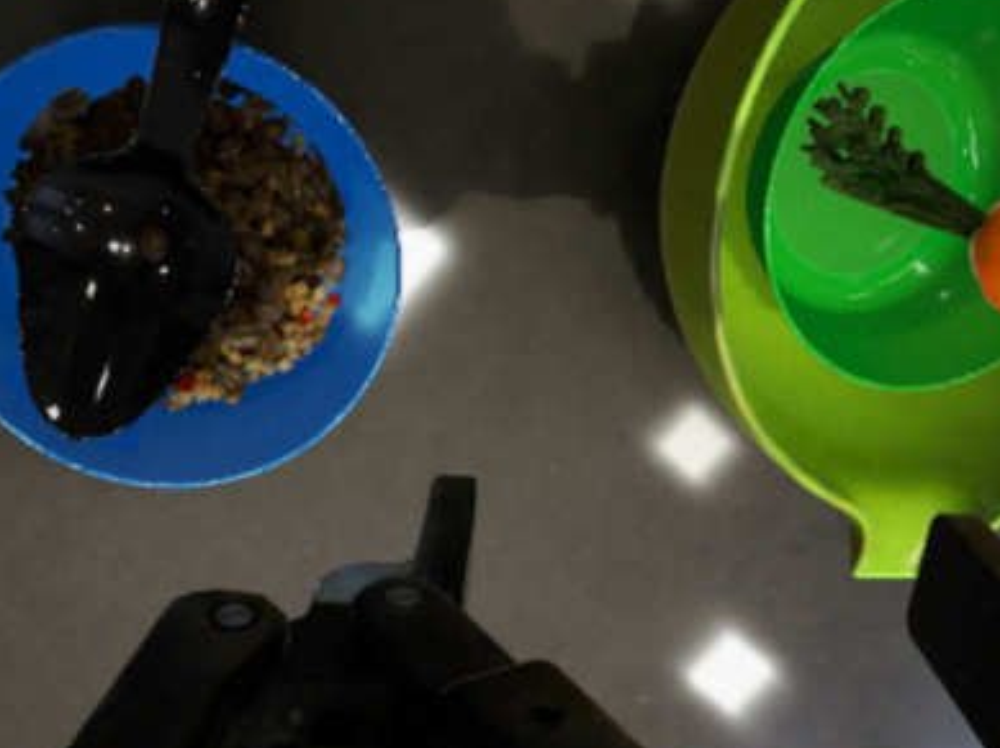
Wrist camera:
measured fingertip distance to the spot at [708, 587] (m): 0.24
tool tip to the black spoon @ [127, 312] (m): 0.18
lateral and vertical fingertip move to the spot at [713, 687] (m): 0.06 to the right and 0.17 down
camera depth of the spot at [713, 687] (m): 0.42
